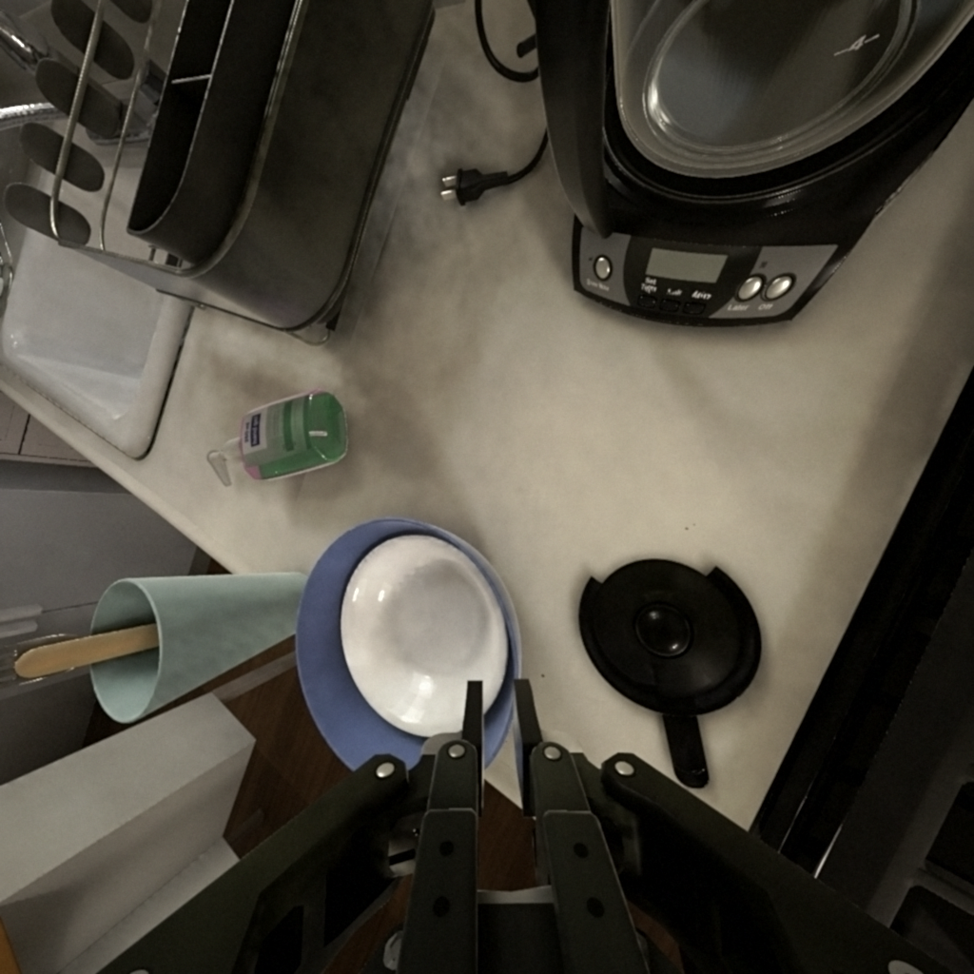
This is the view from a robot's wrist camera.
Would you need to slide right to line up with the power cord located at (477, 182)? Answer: No
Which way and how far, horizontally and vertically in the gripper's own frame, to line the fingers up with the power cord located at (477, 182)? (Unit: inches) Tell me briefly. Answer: Shift 0.5 in left and 13.8 in up.
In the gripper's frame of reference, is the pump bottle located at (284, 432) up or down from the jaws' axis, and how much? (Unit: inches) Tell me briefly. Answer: Looks like 5.9 in up.
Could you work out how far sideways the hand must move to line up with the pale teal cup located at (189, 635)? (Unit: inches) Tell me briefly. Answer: Best guess: 7.8 in left.
